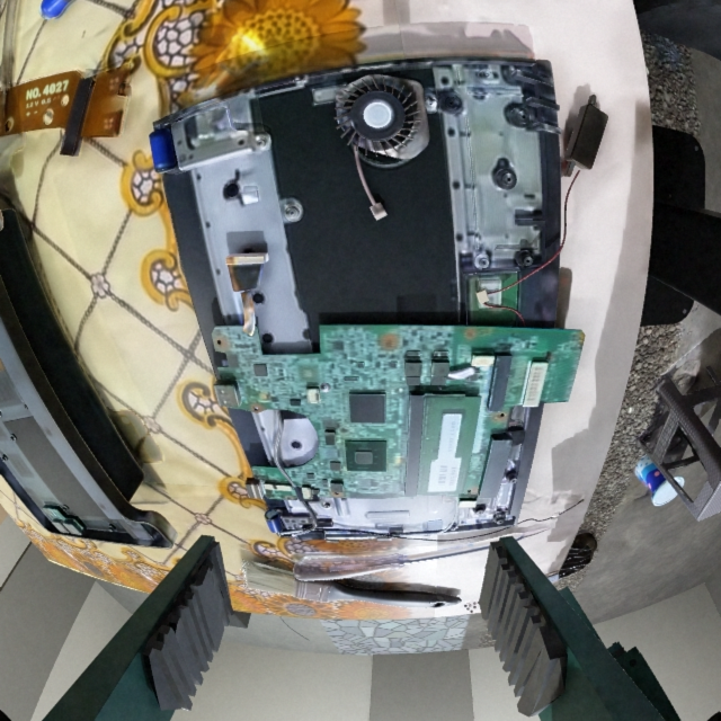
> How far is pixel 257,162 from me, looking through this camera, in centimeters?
13.6
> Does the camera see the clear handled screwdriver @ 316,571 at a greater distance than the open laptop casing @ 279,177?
Yes.
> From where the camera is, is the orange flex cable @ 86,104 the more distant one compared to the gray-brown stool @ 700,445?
No.
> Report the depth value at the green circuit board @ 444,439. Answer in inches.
7.3
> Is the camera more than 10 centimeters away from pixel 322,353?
Yes.
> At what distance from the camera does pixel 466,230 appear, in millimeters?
147
